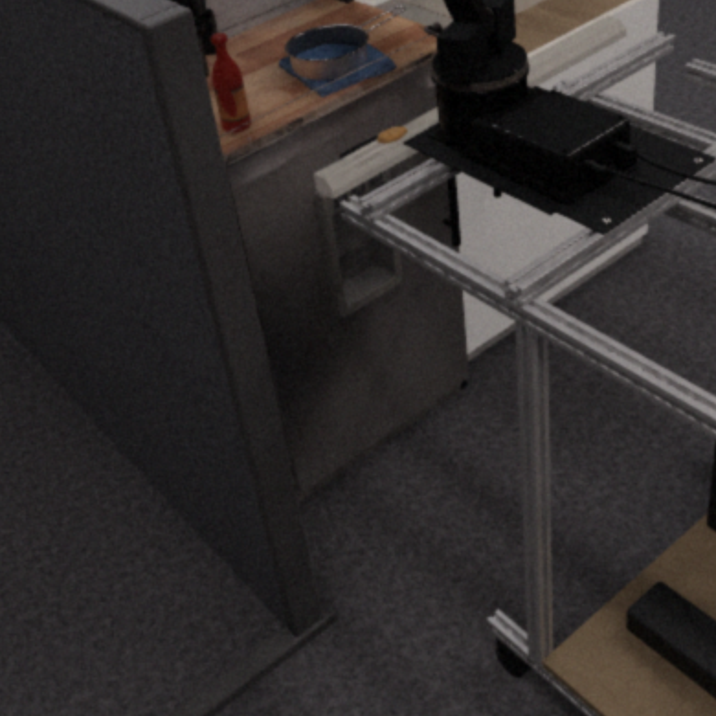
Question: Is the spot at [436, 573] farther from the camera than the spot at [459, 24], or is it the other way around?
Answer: spot at [436, 573]

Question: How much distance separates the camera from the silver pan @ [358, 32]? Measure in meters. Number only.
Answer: 1.25

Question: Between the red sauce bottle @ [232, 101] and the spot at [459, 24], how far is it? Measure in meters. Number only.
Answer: 0.28

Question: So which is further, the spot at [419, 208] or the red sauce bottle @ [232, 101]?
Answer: spot at [419, 208]

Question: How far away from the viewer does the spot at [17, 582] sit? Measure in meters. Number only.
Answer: 1.50

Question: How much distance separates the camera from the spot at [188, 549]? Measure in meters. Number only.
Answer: 1.51

